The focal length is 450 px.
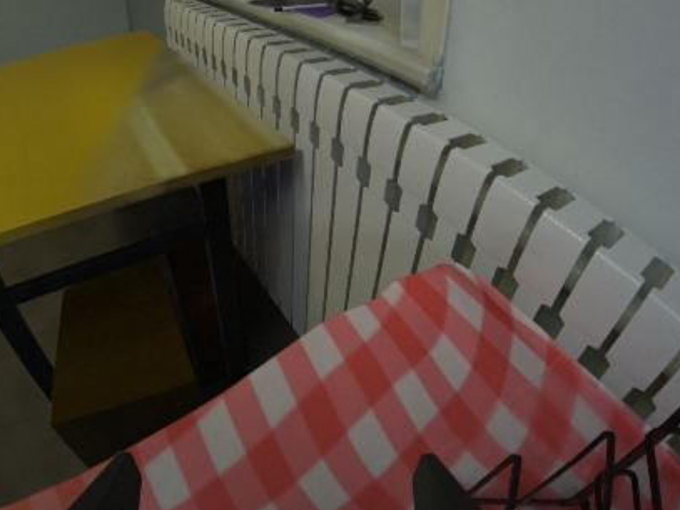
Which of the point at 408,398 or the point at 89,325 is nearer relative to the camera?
the point at 408,398

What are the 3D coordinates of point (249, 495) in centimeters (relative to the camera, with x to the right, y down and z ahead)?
(-6.7, 19.7, 32.5)

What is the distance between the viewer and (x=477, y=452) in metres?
0.368

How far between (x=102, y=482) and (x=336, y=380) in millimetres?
339

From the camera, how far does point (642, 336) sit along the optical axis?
365 millimetres

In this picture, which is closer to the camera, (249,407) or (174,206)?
(249,407)

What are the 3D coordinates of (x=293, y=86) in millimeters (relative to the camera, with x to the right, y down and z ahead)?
(-80, -300, 758)

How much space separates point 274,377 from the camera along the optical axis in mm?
410

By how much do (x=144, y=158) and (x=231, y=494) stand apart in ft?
1.999

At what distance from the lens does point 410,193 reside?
598 mm

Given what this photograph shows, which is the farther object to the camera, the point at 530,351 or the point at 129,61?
the point at 129,61

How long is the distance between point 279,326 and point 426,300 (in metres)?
0.967

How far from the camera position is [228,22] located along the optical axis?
0.962m

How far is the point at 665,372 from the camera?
37.0 cm

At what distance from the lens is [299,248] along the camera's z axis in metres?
0.971

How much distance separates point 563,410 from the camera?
399mm

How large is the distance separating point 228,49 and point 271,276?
59.5 cm

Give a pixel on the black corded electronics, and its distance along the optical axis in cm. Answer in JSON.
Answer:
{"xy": [338, 4], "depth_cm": 71.5}
